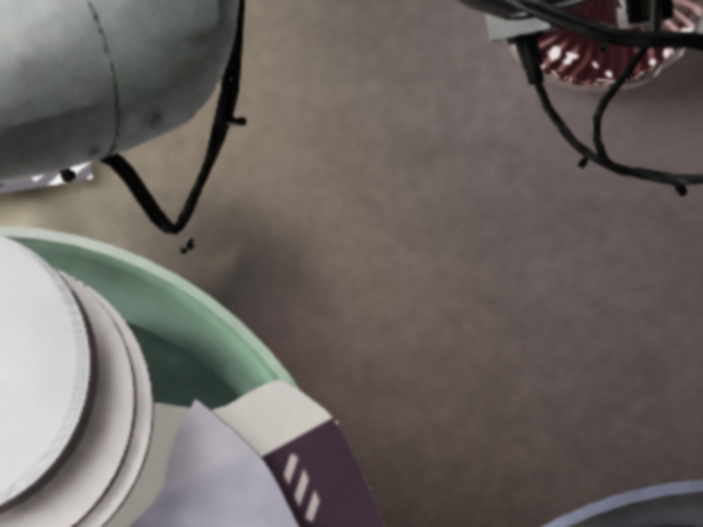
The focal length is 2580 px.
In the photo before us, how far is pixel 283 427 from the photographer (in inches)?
62.27

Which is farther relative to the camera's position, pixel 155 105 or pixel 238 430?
pixel 238 430

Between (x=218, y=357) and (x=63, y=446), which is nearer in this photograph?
(x=63, y=446)

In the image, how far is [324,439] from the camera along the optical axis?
5.177ft

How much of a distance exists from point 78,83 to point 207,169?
13.8 centimetres

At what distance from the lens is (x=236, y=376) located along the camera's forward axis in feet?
5.756

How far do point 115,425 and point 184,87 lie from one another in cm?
36.5

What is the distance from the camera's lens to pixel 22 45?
1.192 m

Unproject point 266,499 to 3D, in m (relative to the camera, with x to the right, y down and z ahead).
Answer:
(-0.051, 0.143, 1.570)

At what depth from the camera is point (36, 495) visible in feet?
5.072

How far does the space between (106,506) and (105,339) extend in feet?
0.332

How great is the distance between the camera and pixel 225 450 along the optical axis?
157.6 centimetres

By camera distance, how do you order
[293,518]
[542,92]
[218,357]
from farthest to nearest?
[218,357] > [293,518] > [542,92]

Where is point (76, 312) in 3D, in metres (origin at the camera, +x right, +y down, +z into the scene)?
(-0.165, 0.029, 1.548)

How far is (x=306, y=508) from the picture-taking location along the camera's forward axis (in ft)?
5.168

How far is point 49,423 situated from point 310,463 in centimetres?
16.3

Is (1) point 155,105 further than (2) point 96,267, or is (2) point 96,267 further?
(2) point 96,267

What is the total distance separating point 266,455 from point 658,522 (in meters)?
0.333

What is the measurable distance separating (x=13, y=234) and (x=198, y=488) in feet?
0.639

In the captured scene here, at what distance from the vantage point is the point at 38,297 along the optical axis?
155.5cm

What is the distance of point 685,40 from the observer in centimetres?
129.4

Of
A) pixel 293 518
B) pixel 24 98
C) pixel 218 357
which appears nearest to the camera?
pixel 24 98

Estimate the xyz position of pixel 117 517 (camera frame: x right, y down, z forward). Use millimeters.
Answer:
(-144, 156, 1589)
